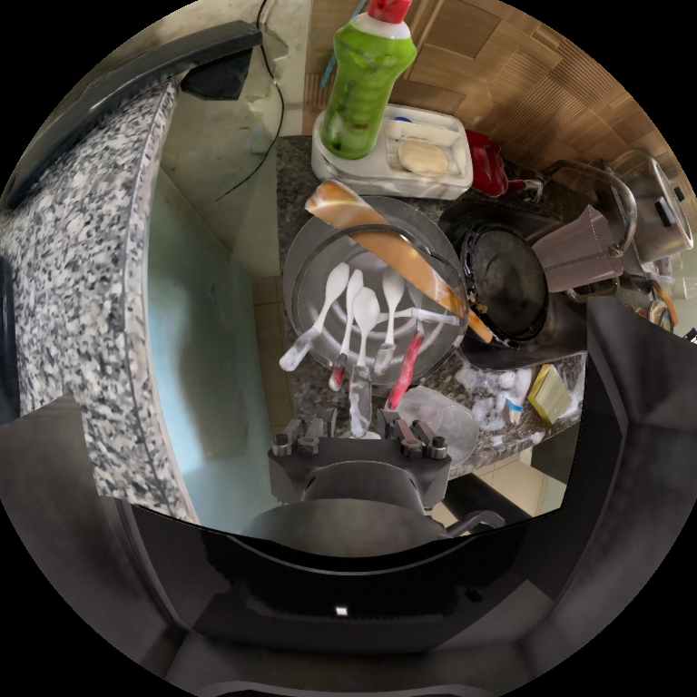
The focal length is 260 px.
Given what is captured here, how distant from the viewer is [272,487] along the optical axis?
11.5cm

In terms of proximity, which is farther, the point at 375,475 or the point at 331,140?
the point at 331,140

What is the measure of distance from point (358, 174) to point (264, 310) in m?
0.964

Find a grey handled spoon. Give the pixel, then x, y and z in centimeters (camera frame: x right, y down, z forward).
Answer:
[361, 397], at (1.4, 5.3, 27.6)

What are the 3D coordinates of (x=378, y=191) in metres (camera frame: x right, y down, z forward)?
(0.041, -0.213, 0.308)

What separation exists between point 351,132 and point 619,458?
312mm

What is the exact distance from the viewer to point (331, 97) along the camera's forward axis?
0.177 meters

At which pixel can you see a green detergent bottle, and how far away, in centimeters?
(355,118), 19.0 centimeters

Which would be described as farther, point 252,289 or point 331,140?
point 252,289

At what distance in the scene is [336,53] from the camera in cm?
11.4

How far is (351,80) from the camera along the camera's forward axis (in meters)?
0.141

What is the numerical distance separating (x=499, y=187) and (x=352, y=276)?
0.302m

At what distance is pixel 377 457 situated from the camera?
0.393ft

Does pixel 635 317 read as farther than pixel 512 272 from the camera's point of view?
No

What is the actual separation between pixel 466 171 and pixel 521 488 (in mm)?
2032

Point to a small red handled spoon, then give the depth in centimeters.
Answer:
(342, 362), 27.1 centimeters

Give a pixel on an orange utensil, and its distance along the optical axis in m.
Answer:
(394, 244), 0.283 m

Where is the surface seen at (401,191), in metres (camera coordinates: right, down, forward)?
(0.074, -0.217, 0.313)

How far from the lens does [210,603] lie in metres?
0.012

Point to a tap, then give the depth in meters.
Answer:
[533,189], 0.295 meters

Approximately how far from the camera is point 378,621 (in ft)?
0.038

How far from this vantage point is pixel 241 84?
0.140m
